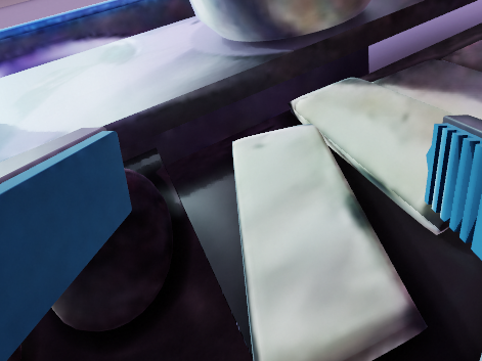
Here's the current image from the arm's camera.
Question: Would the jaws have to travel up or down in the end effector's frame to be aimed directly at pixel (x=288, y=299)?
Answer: down

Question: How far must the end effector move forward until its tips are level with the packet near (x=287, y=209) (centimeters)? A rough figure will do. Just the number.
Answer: 9

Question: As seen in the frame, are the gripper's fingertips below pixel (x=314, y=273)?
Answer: no

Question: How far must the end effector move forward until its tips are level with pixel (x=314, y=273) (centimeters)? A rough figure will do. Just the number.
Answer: 5

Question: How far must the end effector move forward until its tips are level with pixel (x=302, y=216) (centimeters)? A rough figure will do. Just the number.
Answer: 8

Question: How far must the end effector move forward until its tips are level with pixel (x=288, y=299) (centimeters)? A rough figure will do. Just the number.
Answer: 4

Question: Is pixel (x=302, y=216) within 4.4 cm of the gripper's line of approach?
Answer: no

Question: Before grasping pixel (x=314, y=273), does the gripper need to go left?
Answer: no

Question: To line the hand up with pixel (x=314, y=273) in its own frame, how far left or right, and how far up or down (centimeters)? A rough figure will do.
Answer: right 2; down 7

